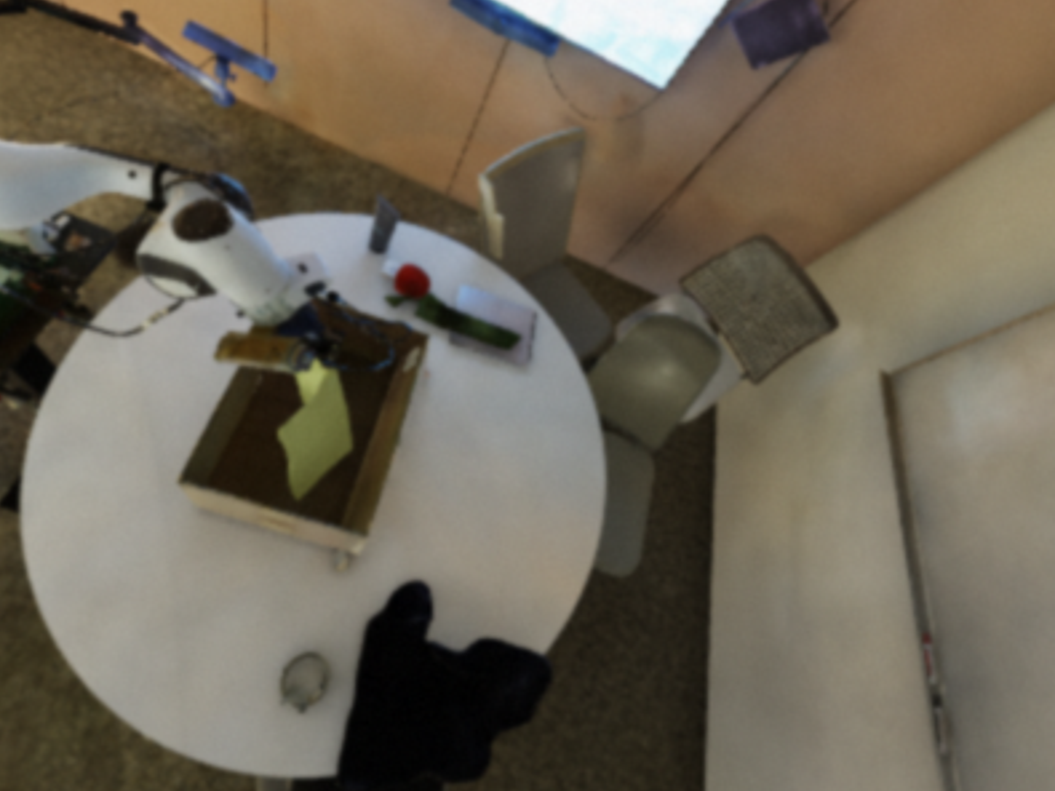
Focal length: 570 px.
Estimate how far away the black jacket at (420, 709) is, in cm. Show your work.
Actual size ≈ 32.6 cm
Endpoints: (355, 669), (491, 752)
Apparent size = √((491 − 355)² + (752 − 669)²) = 159 px
Distance = focal length × actual size ÷ apparent size = 570 × 32.6 ÷ 159 = 116.9 cm
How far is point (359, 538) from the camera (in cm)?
112.1
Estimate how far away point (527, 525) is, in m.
1.49
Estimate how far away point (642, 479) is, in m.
1.97
